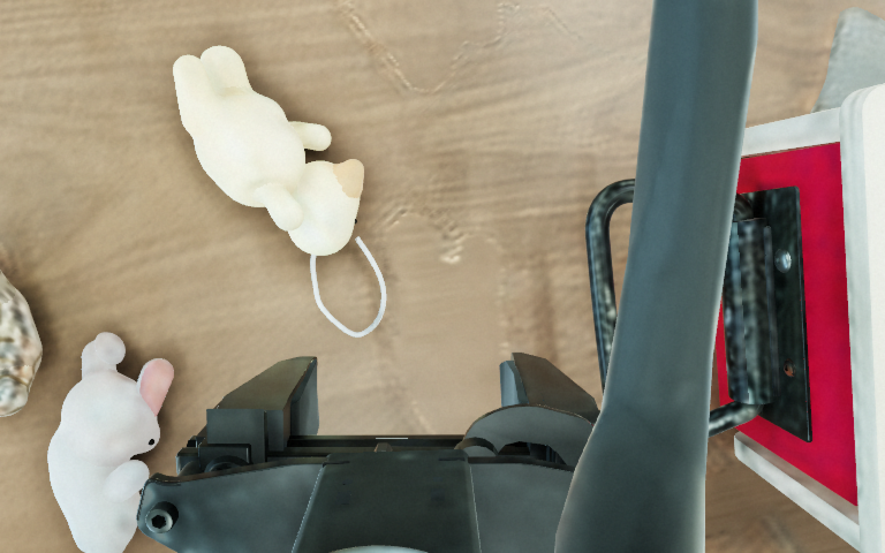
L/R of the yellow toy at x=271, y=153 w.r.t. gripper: left
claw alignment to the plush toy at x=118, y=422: 112 mm left / 30 mm down
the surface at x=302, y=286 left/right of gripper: left
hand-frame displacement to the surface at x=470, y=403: 20 mm right / 35 mm down / 81 mm forward
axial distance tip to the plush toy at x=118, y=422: 47 mm
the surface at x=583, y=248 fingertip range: 115 mm
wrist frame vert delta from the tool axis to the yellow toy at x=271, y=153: 68 mm up
